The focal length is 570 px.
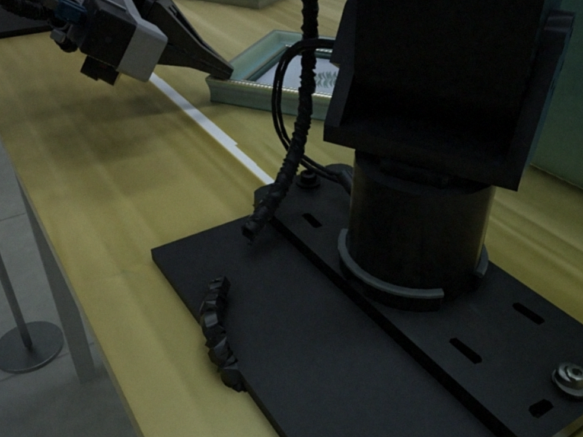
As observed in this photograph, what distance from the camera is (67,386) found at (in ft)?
3.753

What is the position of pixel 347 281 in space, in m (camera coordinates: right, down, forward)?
(0.026, 0.030, 0.268)

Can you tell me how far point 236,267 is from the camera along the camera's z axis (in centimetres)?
29.0

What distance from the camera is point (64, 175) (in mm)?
376

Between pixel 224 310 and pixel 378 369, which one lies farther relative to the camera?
pixel 224 310

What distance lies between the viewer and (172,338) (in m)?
0.259

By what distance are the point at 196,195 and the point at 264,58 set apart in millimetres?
219

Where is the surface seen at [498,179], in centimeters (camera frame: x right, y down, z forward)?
(7.8, -1.5, 21.5)

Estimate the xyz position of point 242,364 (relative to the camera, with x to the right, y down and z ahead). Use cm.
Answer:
(-2.1, 6.1, 23.8)

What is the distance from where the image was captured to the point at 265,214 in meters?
0.296

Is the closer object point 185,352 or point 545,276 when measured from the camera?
point 185,352

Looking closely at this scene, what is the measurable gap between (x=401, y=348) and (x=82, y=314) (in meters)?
0.160

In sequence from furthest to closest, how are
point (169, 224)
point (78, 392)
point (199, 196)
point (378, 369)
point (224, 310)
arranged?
point (78, 392) > point (199, 196) > point (169, 224) > point (224, 310) > point (378, 369)

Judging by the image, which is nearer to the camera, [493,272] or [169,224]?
[493,272]

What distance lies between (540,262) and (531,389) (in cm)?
10.6

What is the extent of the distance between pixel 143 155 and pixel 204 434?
23.2 centimetres

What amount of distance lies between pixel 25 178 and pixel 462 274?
28.2 cm

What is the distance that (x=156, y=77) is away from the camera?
52.2 cm

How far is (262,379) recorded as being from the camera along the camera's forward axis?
232mm

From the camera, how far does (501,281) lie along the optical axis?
0.269 m

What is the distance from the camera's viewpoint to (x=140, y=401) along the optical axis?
0.231 meters

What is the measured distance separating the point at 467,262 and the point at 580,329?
55 millimetres

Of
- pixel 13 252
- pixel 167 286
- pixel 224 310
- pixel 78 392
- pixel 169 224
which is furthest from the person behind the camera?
pixel 13 252
